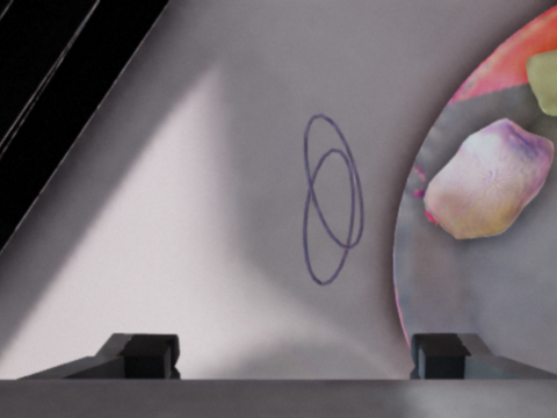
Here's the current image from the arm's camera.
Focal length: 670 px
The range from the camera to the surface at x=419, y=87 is 309 millimeters.
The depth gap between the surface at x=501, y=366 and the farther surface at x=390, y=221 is 184 millimeters.
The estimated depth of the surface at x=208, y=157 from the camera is 324 millimeters.
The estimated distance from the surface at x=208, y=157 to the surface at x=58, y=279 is 97 millimeters.
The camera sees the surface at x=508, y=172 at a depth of 276 millimeters.
